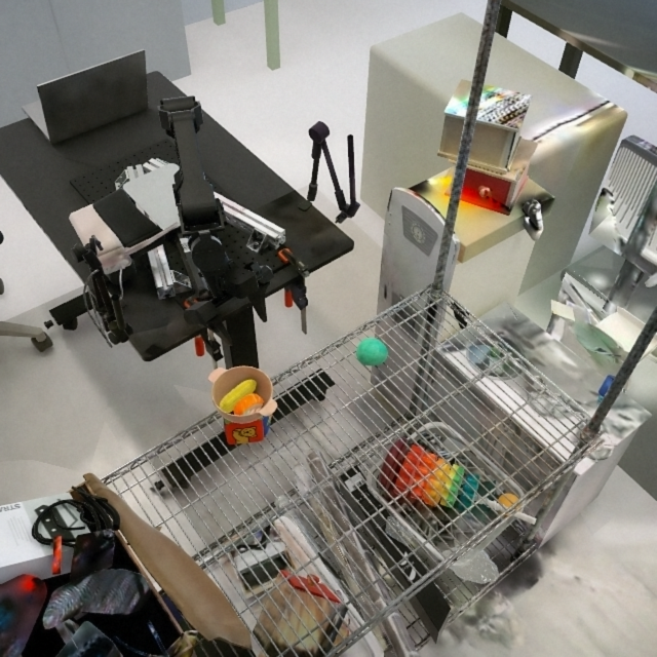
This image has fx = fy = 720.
- What distance is the long black box near <434, 604> from the camera at, in m? A rough figure will do.
= 1.7
- how far apart the laptop near <106, 91> and the spot at pixel <435, 253>
Measure in m. A rough figure will do.
= 1.0
- I need to know which of the yellow corn toy near <229, 399> and the spot at pixel <221, 143> is farther from the camera.
= spot at pixel <221, 143>
- Could you estimate how far the laptop near <106, 91> is from the camera, in m? A rough figure will do.
= 2.0
- need distance the yellow corn toy near <229, 399> to the spot at pixel <221, 143>
Measure in m. A rough figure will do.
= 0.9
- camera to the spot at pixel <68, 313> distance pls
Measure in m. A rough figure will do.
= 2.5
